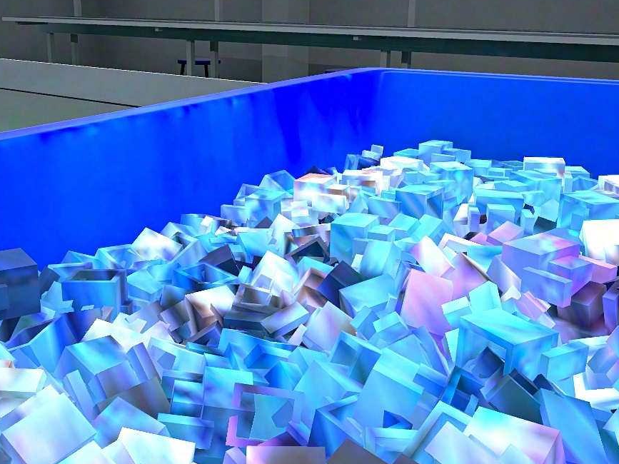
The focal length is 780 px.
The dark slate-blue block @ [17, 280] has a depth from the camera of 213mm.
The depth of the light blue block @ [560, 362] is 174mm.
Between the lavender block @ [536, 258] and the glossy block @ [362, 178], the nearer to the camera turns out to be the lavender block.
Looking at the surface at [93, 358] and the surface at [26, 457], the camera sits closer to the surface at [26, 457].
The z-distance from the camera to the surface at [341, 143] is 440mm.
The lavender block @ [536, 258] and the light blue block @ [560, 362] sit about 35mm from each other.
